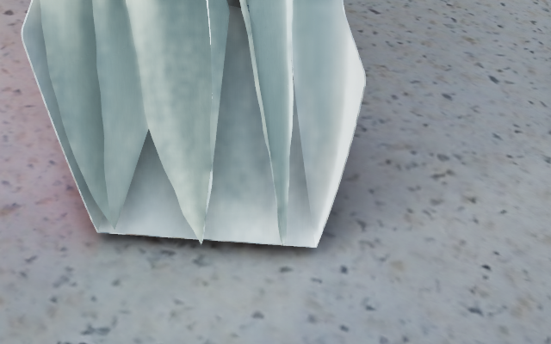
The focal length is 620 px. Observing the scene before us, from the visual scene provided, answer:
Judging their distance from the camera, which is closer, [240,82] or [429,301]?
[429,301]

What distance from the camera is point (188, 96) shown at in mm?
163

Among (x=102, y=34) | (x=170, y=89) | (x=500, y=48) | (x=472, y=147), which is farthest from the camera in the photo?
(x=500, y=48)

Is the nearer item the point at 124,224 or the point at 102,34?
the point at 102,34

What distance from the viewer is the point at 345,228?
0.543 feet

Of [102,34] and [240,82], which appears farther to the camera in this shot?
[240,82]

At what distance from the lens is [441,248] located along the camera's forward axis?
0.544ft

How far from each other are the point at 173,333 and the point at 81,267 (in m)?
0.028

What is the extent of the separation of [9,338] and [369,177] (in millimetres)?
104

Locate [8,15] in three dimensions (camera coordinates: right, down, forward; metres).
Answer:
(-0.092, -0.054, 0.215)

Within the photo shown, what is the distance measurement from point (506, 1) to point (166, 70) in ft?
0.658

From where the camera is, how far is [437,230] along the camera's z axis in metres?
0.171

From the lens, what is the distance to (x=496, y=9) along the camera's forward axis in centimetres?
27.9

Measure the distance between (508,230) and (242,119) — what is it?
0.083 meters

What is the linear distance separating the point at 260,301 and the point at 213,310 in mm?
11

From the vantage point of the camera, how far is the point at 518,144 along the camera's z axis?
20.6 cm

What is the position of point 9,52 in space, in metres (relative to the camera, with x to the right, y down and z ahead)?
(-0.085, -0.038, 0.199)

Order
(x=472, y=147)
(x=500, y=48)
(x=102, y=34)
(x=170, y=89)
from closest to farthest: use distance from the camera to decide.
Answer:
(x=102, y=34), (x=170, y=89), (x=472, y=147), (x=500, y=48)

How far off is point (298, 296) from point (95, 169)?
0.056 meters

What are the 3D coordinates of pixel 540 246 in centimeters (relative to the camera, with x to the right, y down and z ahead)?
(7.3, 2.1, 17.2)

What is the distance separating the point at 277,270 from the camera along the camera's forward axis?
15.2 centimetres

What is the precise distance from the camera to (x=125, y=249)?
0.149 m

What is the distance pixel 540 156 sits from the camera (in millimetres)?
203
